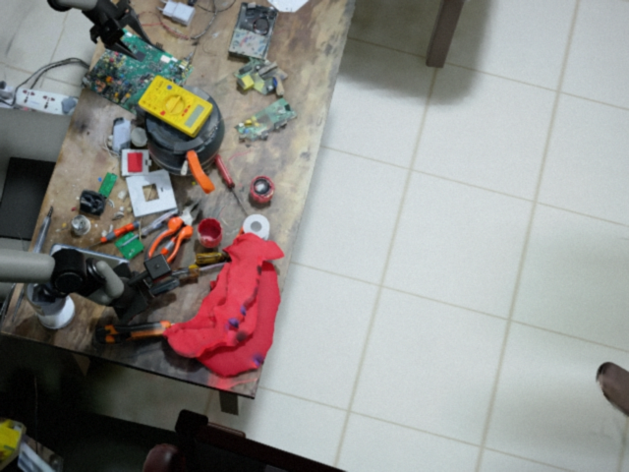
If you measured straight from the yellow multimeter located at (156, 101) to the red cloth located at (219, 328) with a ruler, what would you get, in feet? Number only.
1.5
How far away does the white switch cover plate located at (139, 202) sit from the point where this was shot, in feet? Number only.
8.2
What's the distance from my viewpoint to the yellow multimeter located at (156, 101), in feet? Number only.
8.0
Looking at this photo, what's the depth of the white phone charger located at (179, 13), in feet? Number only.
8.6
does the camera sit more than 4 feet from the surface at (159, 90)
yes
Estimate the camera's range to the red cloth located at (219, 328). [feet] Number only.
7.7
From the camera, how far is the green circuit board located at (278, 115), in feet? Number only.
8.5
